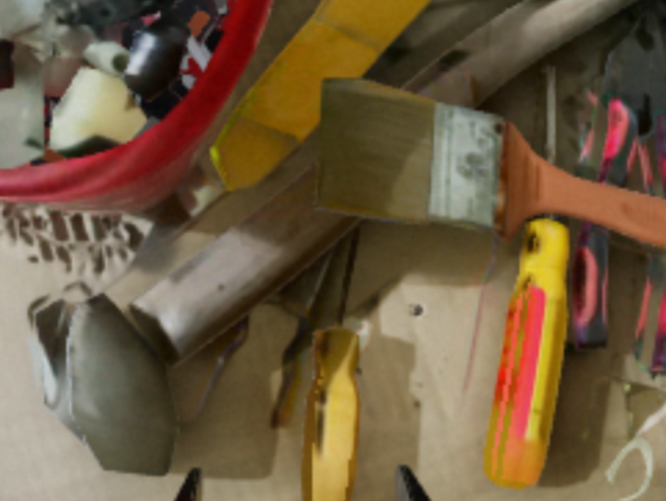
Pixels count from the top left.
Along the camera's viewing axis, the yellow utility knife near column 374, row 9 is 26.8 cm out.
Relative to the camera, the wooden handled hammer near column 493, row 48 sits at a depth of 25.4 cm.
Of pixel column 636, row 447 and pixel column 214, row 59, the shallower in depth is pixel column 214, row 59.
